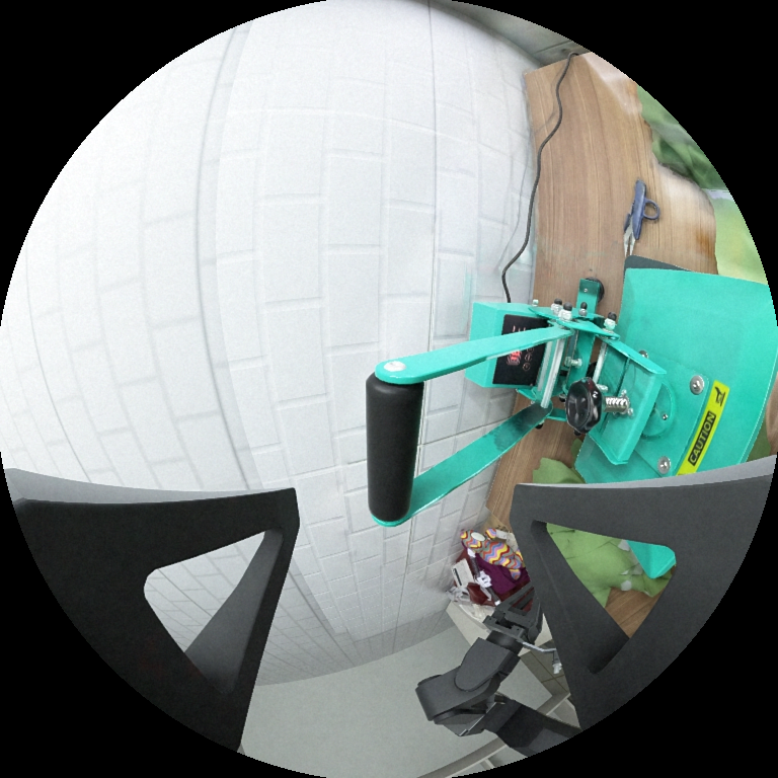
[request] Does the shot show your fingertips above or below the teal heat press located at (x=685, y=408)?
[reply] below
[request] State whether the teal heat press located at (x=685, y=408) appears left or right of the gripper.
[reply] right
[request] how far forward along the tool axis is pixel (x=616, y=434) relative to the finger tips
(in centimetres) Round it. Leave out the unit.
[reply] 12
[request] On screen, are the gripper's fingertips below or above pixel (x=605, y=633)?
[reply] above
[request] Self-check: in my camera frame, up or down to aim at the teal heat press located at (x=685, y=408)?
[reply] up
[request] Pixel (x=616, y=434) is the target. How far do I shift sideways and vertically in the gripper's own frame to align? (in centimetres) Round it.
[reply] 22 right; 2 down
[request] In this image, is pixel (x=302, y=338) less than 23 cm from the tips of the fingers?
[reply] no
